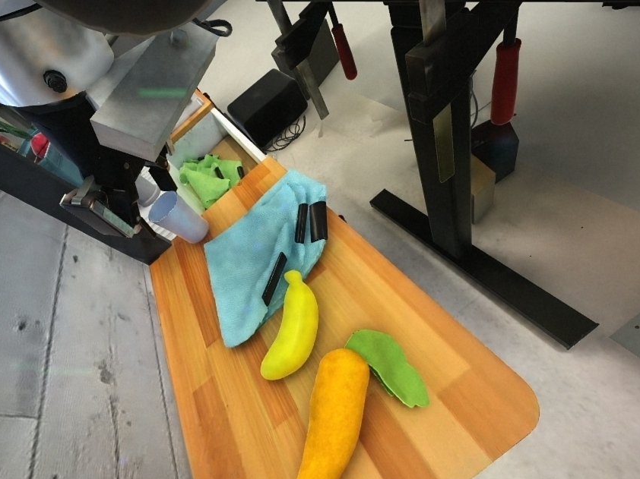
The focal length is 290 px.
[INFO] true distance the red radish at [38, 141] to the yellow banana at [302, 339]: 58 cm
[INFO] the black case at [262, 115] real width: 37 cm
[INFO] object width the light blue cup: 4 cm
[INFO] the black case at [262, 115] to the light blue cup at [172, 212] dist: 122 cm
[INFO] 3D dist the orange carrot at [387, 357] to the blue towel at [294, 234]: 15 cm
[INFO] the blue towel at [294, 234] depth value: 31 cm
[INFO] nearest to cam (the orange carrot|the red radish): the orange carrot
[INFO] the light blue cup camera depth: 35 cm
